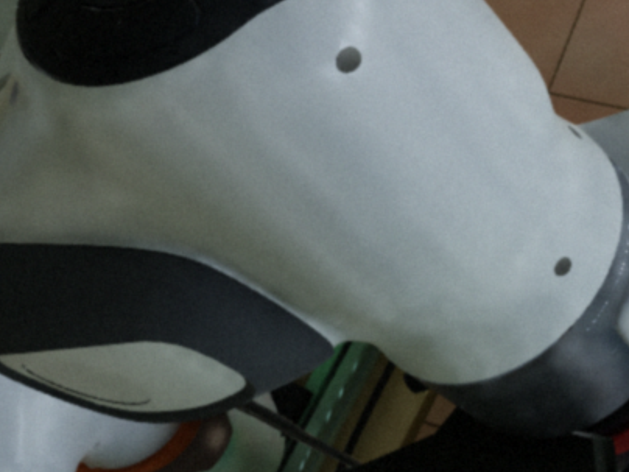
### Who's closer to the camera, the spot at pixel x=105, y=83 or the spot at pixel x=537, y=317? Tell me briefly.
Looks like the spot at pixel x=105, y=83.

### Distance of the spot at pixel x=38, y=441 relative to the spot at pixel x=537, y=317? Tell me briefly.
About 20 in.

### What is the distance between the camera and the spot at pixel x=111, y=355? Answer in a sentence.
It's about 11 in away.

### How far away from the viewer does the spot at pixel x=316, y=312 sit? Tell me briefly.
Roughly 10 in.

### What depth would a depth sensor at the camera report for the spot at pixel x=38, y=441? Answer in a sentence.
The camera is 27 in from the spot at pixel x=38, y=441.

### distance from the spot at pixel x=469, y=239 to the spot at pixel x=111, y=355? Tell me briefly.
About 4 in, straight-line.

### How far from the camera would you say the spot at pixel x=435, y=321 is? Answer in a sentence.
I'd say 10 in.

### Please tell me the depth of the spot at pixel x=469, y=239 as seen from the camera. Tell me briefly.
Estimated at 9 in.

